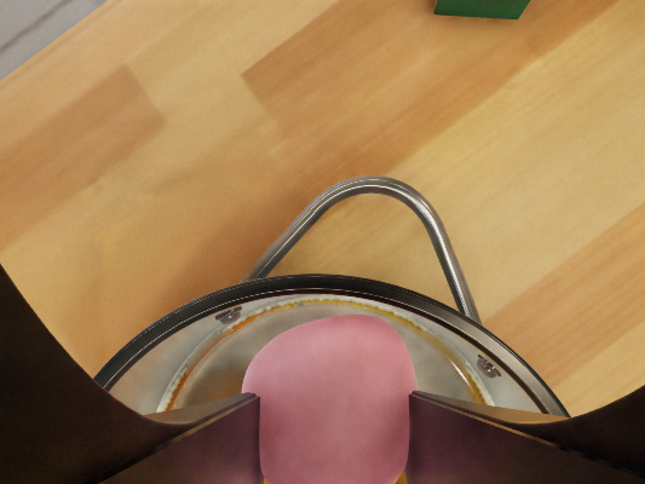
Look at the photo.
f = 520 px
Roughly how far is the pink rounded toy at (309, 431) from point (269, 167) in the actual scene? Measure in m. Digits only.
0.106
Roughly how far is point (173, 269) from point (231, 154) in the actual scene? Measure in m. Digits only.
0.045
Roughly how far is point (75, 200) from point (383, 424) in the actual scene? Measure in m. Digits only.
0.139
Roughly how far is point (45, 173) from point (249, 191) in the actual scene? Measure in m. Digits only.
0.075
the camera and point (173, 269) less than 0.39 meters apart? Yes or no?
yes
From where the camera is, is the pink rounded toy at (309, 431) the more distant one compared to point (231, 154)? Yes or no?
no
